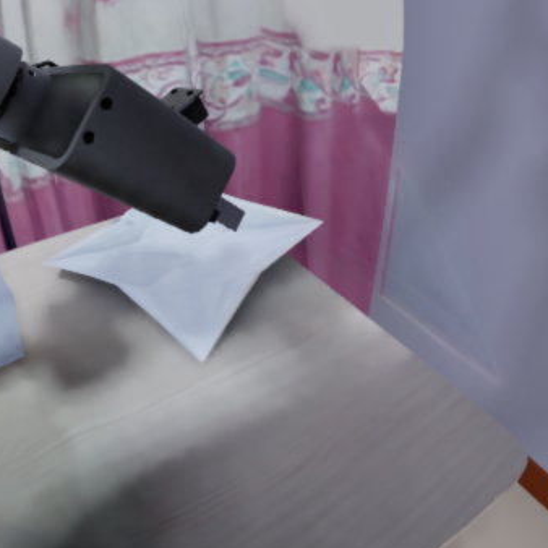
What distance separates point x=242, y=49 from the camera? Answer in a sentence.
The scene depth at point x=242, y=49 is 732mm.
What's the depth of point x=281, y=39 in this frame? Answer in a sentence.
The image puts point x=281, y=39 at a depth of 811mm.
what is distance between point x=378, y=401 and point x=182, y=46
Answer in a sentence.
The segment joining point x=378, y=401 and point x=182, y=46 has a length of 568mm.
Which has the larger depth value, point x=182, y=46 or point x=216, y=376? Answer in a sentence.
When point x=182, y=46 and point x=216, y=376 are compared by camera distance, the farther is point x=182, y=46.
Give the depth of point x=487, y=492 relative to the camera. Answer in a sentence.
The distance between the camera and point x=487, y=492 comes out to 249mm.
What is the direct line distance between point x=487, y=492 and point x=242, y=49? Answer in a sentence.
A string stretched from point x=487, y=492 to point x=242, y=49 would measure 728mm.
